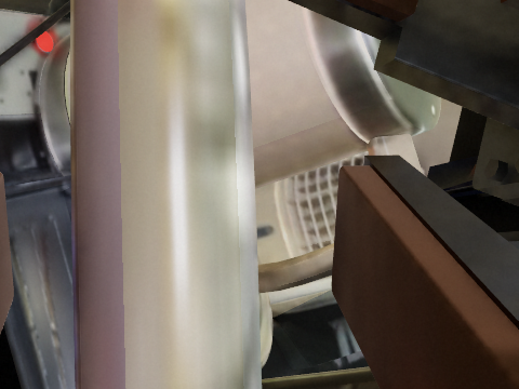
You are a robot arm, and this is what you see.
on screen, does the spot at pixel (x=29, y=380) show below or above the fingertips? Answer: Below.
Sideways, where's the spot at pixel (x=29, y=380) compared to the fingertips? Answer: 7.5 cm to the left.
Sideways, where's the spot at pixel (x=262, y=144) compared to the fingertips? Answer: 6.5 cm to the right.
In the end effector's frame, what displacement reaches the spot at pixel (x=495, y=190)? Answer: 5.8 cm to the right, then 1.2 cm down, then 4.6 cm forward.
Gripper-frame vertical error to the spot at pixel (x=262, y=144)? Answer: 9.4 cm down.
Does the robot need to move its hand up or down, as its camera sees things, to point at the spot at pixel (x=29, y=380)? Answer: Down.
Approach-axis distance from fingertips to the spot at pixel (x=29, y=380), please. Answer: 30.2 cm.
